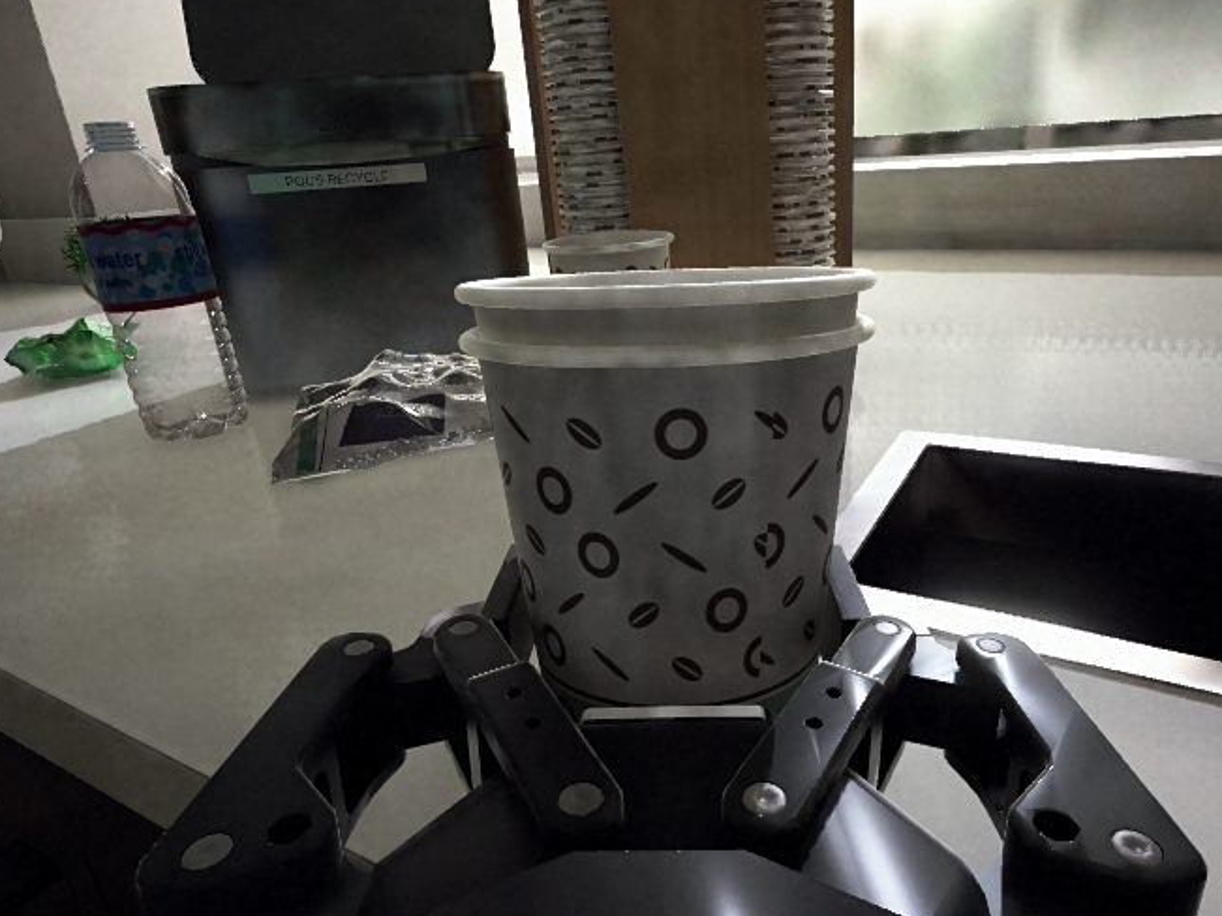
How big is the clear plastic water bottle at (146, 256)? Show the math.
Real span ≈ 19.2 cm
Edge pixels: (102, 122), (207, 436)
Span in pixels = √((207 − 102)² + (436 − 122)²) = 331 px
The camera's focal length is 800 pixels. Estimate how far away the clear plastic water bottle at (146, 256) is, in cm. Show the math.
Depth = focal length × real span / span in pixels = 800 × 19.2 / 331 = 46.4 cm
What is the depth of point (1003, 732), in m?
0.154
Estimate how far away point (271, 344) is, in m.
0.598
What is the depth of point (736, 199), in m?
0.513
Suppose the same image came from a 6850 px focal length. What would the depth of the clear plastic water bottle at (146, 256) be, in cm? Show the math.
Depth = focal length × real span / span in pixels = 6850 × 19.2 / 331 = 397.3 cm
